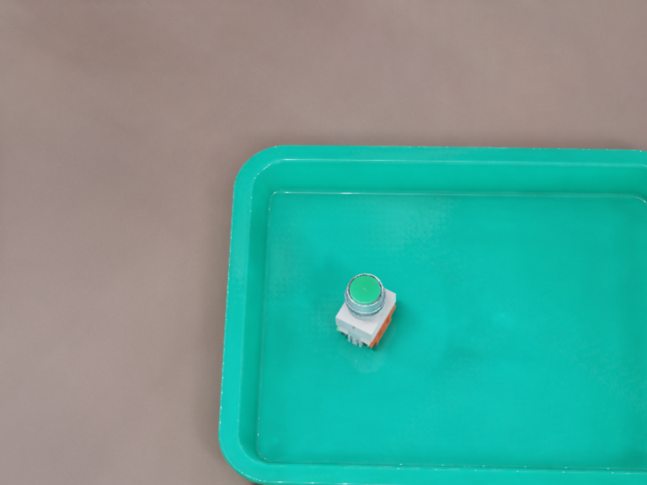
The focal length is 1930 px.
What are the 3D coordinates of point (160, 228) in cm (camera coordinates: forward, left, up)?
(145.1, 12.2, 1.0)

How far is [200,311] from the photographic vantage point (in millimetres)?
1420

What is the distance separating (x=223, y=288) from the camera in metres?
1.427

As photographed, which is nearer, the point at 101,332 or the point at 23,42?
the point at 101,332

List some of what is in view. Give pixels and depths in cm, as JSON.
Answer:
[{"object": "push button", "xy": [360, 315], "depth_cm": 135.7}]

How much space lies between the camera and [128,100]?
150.1 cm

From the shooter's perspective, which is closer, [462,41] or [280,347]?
[280,347]

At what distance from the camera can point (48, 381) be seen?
1400 millimetres

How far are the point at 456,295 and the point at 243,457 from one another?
0.204 m

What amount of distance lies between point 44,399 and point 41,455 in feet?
0.141

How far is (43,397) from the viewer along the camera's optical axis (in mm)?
1394

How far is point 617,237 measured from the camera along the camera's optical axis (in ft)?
4.693

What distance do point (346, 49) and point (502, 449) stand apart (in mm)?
352

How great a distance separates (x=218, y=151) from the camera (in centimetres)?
147.8

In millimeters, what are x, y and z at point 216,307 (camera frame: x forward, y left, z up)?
(1421, 78, -48)

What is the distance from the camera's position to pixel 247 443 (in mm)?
1354

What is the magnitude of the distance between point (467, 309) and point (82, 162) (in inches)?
12.49

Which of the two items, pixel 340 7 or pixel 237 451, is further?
pixel 340 7
